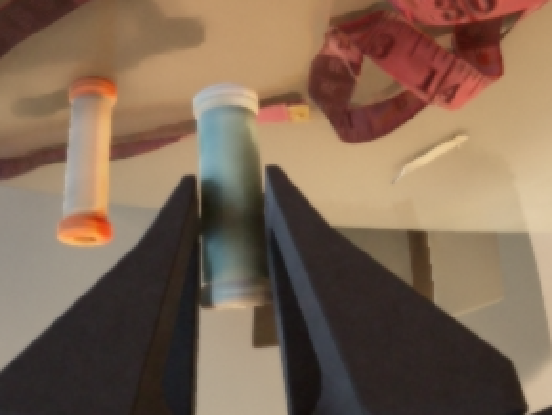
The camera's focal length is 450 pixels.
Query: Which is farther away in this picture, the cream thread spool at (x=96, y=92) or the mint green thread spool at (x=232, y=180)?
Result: The cream thread spool.
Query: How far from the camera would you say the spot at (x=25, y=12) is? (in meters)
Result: 0.106 m.
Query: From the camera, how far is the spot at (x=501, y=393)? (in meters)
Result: 0.043 m.
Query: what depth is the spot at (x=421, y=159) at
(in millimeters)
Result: 275 mm.
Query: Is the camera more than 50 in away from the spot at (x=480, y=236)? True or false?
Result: False.
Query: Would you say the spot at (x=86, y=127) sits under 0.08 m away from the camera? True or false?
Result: False.
